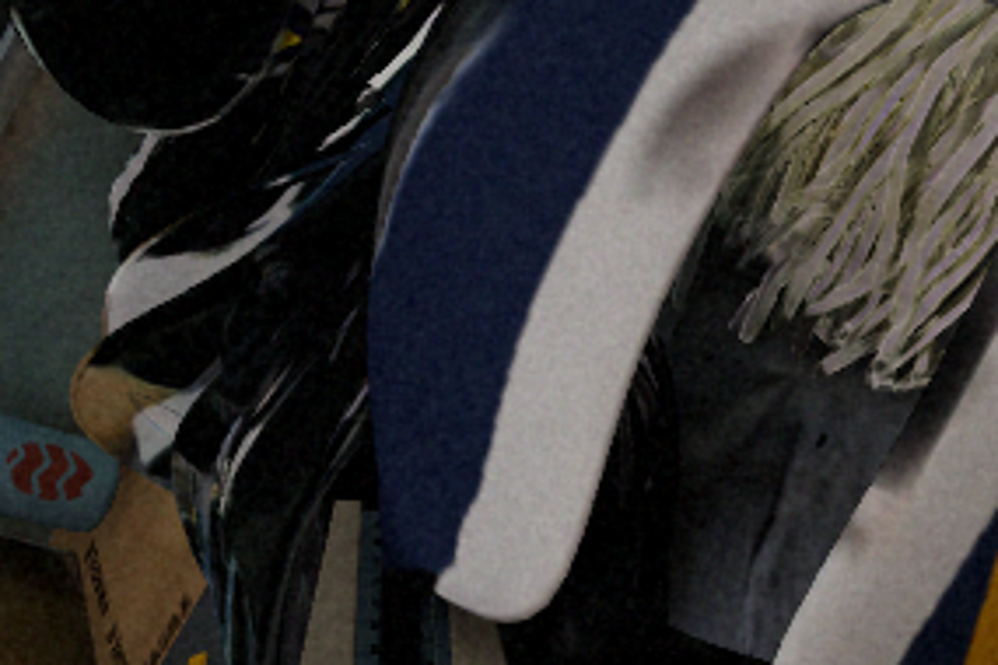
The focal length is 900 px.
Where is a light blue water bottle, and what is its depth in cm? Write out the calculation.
Pixel: (71, 474)
Endpoints: (6, 517), (33, 423)
Size in the image = √((33 − 6)² + (517 − 423)²) = 98 px
True size ≈ 6.9 cm
Depth = focal length × true size ÷ size in the image = 900 × 6.9 ÷ 98 = 63.4 cm
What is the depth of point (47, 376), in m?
0.686
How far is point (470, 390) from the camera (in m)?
0.118
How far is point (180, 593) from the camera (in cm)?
56.1
